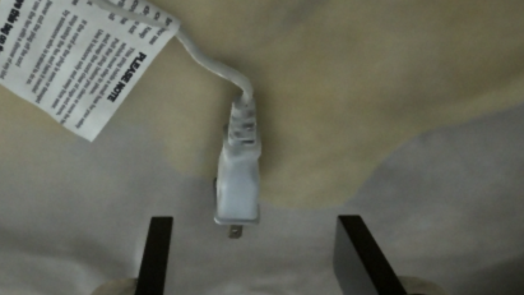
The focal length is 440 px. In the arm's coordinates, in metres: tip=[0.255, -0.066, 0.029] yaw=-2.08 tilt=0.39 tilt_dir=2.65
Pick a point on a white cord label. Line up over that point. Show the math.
White cord label: at (86, 44)
Going straight down, the gripper lands at: (248, 171)
Offset right in the picture ≈ -0.055 m
Offset up in the picture ≈ 0.051 m
Picture right, in the arm's axes = (cos(yaw), sin(yaw)) = (cos(-2.08), sin(-2.08)) = (-0.487, -0.873)
Picture up, in the arm's axes = (-sin(yaw), cos(yaw)) = (0.873, -0.487)
Move = offset right × picture right + offset up × picture up = -0.055 × (-0.487, -0.873) + 0.051 × (0.873, -0.487) = (0.071, 0.023) m
Target = tip + move = (0.255, -0.066) + (0.071, 0.023) = (0.326, -0.043) m
Length of the move = √(0.071² + 0.023²) = 0.075 m
Lined up before moving (within 0.02 m)? 0.075 ≥ 0.02, so no
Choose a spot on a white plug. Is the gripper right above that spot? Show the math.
White plug: at (239, 206)
Going straight down, the gripper lands at: (248, 171)
Offset right in the picture ≈ -0.003 m
Offset up in the picture ≈ -0.018 m
Picture right, in the arm's axes = (cos(yaw), sin(yaw)) = (cos(-2.08), sin(-2.08)) = (-0.487, -0.873)
Picture up, in the arm's axes = (-sin(yaw), cos(yaw)) = (0.873, -0.487)
Move = offset right × picture right + offset up × picture up = -0.003 × (-0.487, -0.873) + (-0.018) × (0.873, -0.487) = (-0.014, 0.011) m
Target = tip + move = (0.255, -0.066) + (-0.014, 0.011) = (0.241, -0.055) m
Length of the move = √((-0.014)² + 0.011²) = 0.018 m
Lined up (within 0.02 m)? 0.018 < 0.02, so yes
